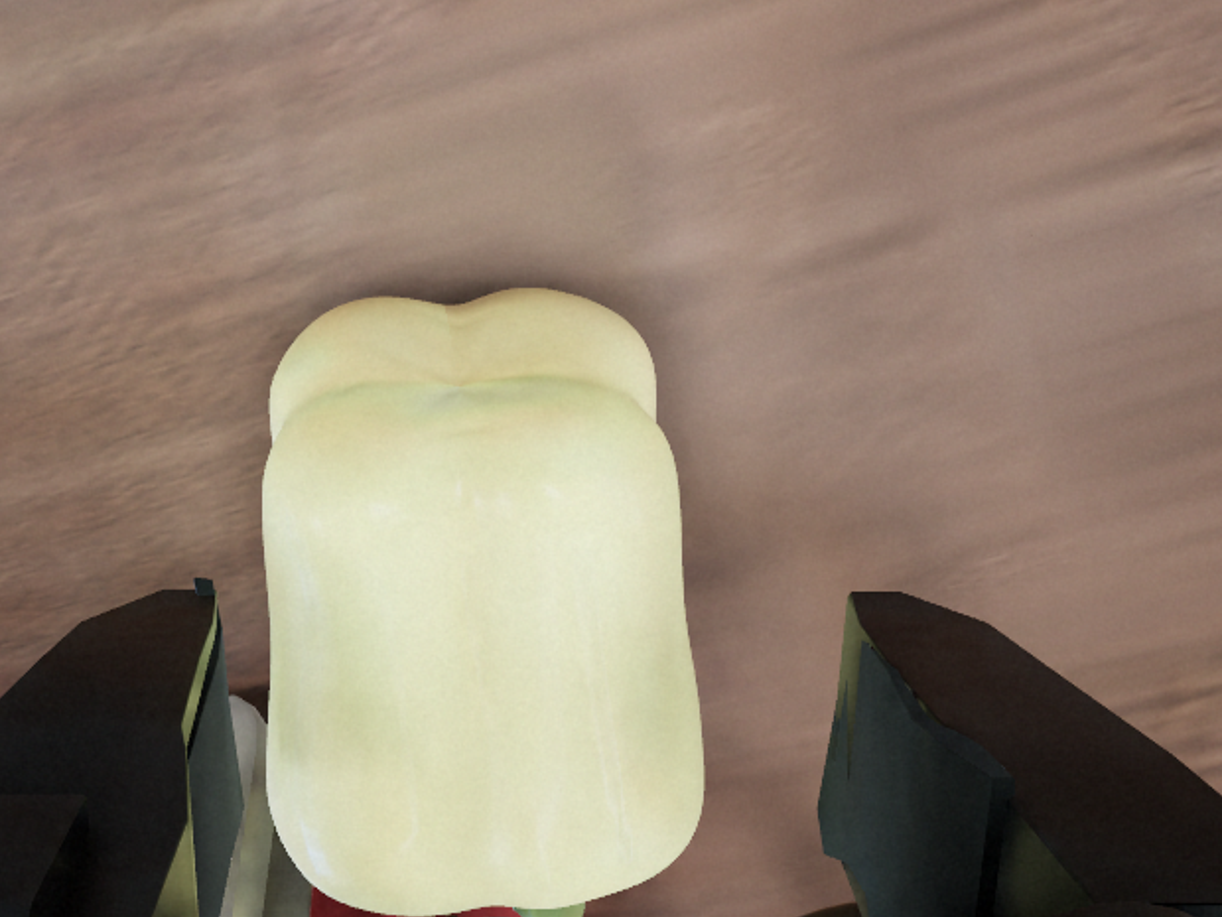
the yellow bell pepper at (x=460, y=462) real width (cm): 3.7
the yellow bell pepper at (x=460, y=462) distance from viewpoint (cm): 12.2
